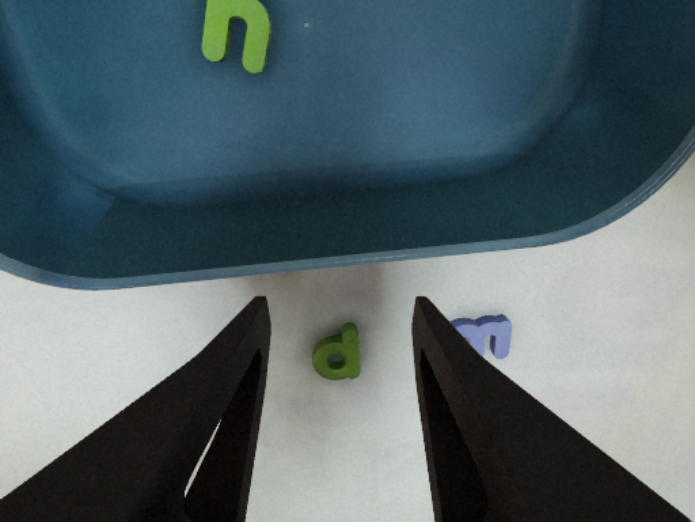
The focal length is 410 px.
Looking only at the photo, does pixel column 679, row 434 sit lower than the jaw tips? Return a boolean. True
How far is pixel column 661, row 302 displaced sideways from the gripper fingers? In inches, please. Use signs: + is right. 6.8
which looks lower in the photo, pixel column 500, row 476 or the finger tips Pixel column 500, row 476
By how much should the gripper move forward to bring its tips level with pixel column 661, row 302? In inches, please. 2.9
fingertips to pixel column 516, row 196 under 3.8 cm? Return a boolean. False
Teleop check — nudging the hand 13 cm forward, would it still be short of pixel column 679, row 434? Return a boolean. False
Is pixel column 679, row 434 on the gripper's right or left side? right
